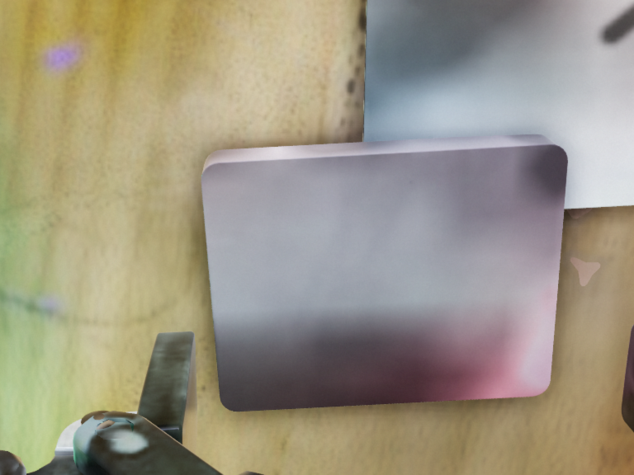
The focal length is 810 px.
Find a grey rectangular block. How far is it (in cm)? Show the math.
Pixel: (429, 308)
Endpoints: (209, 281), (559, 263)
Size in the image = √((559 − 209)² + (281 − 263)²) = 350 px
True size ≈ 7.6 cm
Depth = focal length × true size / size in the image = 810 × 7.6 / 350 = 17.6 cm
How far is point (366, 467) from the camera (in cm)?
20.5
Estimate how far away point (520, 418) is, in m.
0.201
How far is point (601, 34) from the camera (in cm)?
16.7
